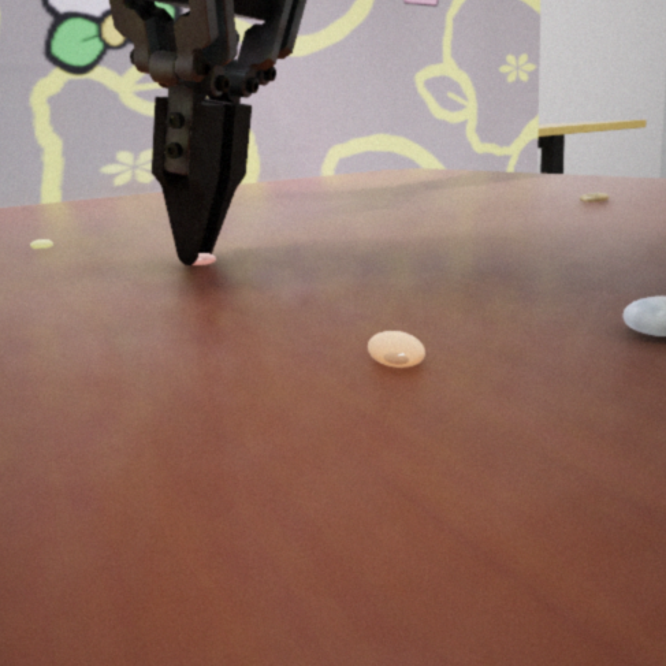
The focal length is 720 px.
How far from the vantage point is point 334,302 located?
20.4 centimetres

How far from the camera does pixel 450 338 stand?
0.17 meters

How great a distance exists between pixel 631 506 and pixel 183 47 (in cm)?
19.3

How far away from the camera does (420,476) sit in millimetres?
102

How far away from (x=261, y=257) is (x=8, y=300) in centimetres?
9.3

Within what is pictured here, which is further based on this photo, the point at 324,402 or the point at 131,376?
the point at 131,376

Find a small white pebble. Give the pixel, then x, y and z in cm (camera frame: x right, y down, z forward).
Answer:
[661, 316], at (6.9, -0.3, 15.2)

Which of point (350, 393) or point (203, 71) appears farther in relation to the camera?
point (203, 71)

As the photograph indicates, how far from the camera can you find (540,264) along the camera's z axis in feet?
0.78

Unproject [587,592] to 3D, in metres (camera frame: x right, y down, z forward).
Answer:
(0.026, 0.027, 0.075)

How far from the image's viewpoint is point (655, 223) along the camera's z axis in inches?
11.94

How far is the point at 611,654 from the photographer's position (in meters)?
0.07

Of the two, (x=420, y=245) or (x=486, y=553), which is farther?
(x=420, y=245)

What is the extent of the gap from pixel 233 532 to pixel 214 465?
2.0 cm

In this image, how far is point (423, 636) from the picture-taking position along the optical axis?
71mm

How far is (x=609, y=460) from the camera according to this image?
103mm

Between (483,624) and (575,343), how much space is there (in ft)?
0.31

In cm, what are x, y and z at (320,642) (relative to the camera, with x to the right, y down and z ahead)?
(-0.1, 3.0, 7.1)
